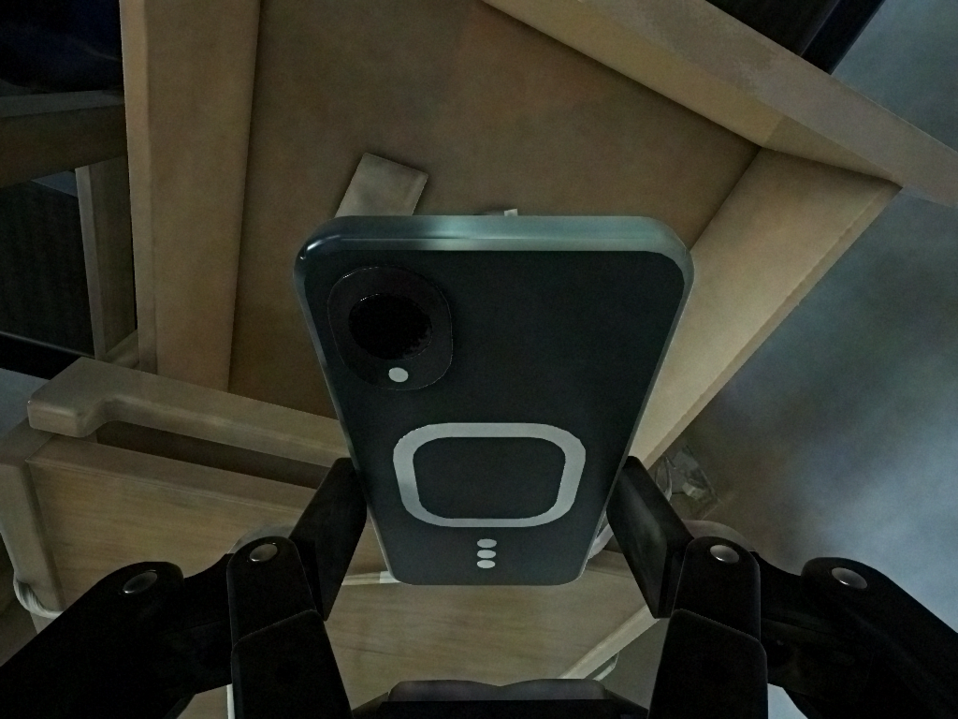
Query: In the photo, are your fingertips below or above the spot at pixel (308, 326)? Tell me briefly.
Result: In the photo, the fingertips are below the spot at pixel (308, 326).
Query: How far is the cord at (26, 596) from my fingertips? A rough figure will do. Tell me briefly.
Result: I'd put it at 30 centimetres.
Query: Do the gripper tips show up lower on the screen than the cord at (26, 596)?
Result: No.
